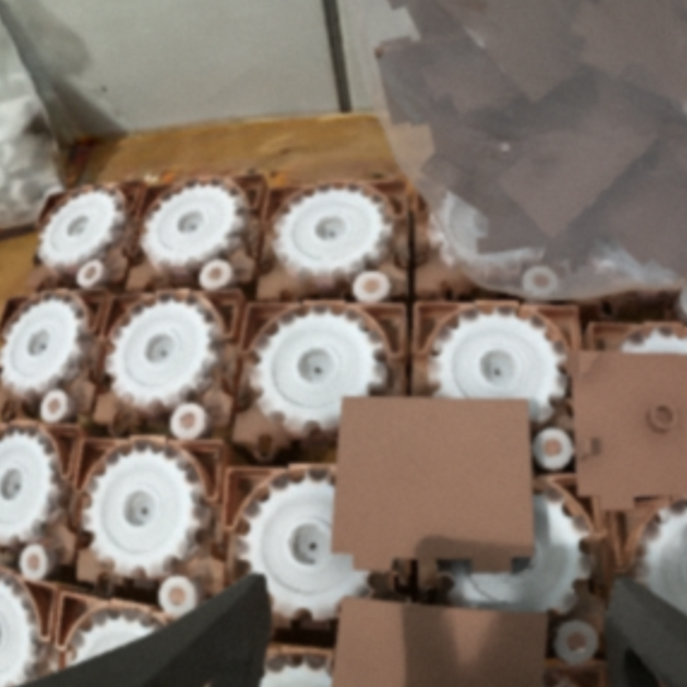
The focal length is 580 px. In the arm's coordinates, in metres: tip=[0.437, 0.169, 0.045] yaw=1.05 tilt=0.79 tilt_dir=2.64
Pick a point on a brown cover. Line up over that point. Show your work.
Brown cover: at (428, 491)
Going straight down, the gripper lands at: (438, 608)
Offset right in the picture ≈ -0.004 m
Offset up in the picture ≈ 0.033 m
Picture right, in the arm's axes = (cos(yaw), sin(yaw)) = (cos(1.05), sin(1.05)) = (0.498, 0.867)
Picture up, in the arm's axes = (-sin(yaw), cos(yaw)) = (-0.867, 0.498)
Move = offset right * picture right + offset up * picture up = -0.004 * (0.498, 0.867) + 0.033 * (-0.867, 0.498) = (-0.031, 0.013) m
New position = tip + move = (0.437, 0.169) + (-0.031, 0.013) = (0.406, 0.182) m
Length of the move = sqrt((-0.031)^2 + 0.013^2) = 0.034 m
Lined up before the move (within 0.02 m)? 0.034 >= 0.02, so no
